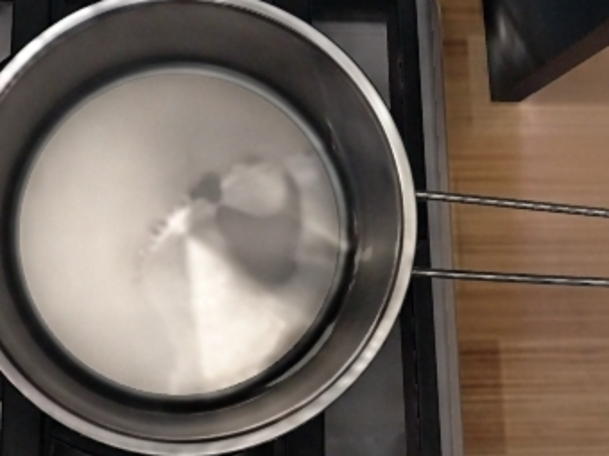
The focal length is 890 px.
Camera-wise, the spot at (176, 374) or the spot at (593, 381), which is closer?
The spot at (176, 374)
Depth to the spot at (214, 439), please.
Around 6.8 in
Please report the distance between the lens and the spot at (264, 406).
Around 7.5 in
